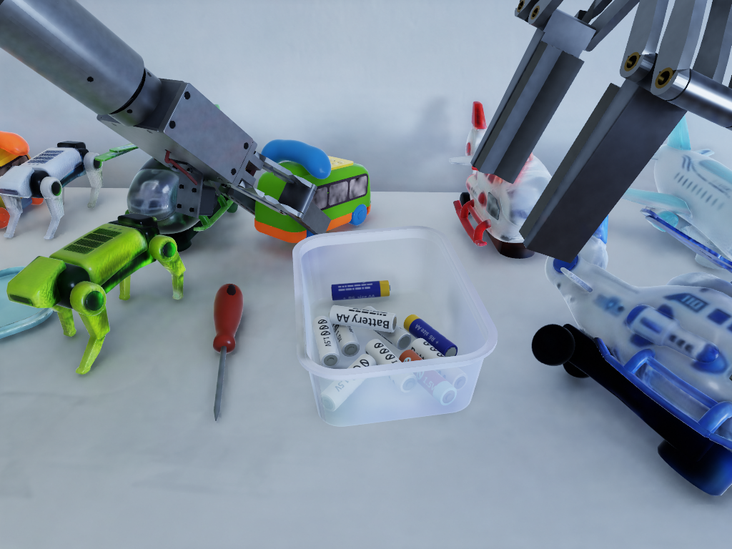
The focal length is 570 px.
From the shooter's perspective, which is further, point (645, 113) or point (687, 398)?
point (687, 398)

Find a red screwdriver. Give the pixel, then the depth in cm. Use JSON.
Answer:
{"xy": [232, 294], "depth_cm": 46.5}

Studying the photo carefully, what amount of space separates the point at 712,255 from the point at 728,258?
0.749ft

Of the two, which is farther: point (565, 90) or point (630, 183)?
point (565, 90)

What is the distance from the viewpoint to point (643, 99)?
0.593 ft

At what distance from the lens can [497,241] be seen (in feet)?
1.844

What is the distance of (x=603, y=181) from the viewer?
0.198 metres

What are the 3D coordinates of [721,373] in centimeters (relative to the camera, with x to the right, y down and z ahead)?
(17.7, 4.9, 28.5)

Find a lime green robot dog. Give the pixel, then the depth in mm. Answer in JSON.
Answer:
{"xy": [64, 269], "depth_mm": 405}

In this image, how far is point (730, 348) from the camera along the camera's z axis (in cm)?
28.8

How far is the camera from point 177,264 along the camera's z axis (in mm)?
488

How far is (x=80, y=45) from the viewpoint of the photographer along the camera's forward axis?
0.344 m

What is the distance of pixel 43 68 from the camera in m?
0.346

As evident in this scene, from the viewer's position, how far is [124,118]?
0.396 metres

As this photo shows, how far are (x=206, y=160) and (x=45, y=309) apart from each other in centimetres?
19.8

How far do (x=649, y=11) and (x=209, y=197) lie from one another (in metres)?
0.365

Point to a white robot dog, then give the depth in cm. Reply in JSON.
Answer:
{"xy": [38, 182], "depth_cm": 61.6}

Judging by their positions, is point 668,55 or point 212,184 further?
point 212,184

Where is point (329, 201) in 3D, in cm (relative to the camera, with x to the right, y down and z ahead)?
(-3.7, -7.3, 56.9)

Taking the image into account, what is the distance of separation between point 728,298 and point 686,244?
0.037 metres

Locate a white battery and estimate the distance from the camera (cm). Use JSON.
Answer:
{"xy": [344, 331], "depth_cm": 42.5}
